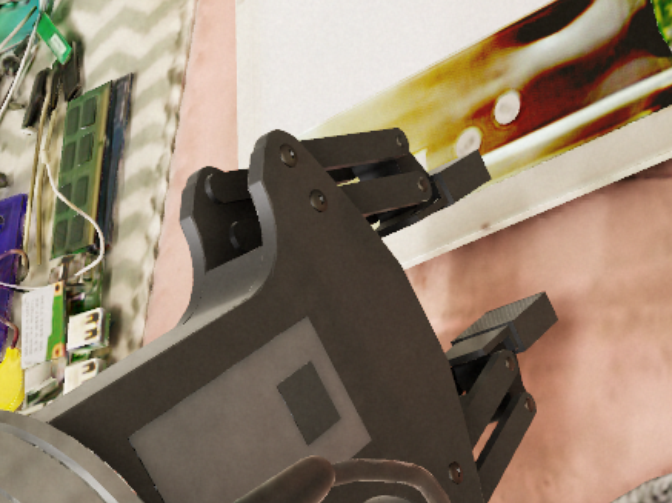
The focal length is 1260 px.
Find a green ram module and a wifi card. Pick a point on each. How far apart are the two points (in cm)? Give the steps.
Green ram module: pixel (86, 133), depth ~ 47.9 cm
Wifi card: pixel (45, 325), depth ~ 45.6 cm
Gap across the image ~ 7.5 cm
Depth gap = 47.9 - 45.6 = 2.3 cm
Total distance = sqrt(gap across the image**2 + depth gap**2) = sqrt(7.5**2 + 2.3**2) = 7.8 cm
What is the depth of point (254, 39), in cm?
41.9
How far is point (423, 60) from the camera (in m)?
0.364
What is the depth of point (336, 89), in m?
0.386
